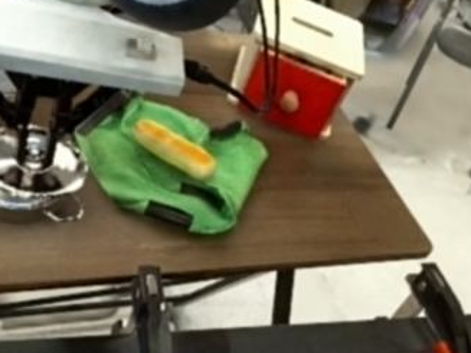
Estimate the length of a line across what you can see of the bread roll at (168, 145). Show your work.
Actual size ≈ 10.1 cm
Endpoints: (133, 125), (213, 171)
Size in pixels = √((213 - 133)² + (171 - 125)²) = 92 px
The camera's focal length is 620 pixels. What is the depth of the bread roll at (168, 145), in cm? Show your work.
Distance from the camera = focal length · actual size / size in pixels = 620 · 10.1 / 92 = 68.1 cm
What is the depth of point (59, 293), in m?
1.365
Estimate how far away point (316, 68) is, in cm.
77.9
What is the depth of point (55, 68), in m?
0.394
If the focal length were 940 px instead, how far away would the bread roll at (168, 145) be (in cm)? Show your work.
Distance from the camera = focal length · actual size / size in pixels = 940 · 10.1 / 92 = 103.2 cm
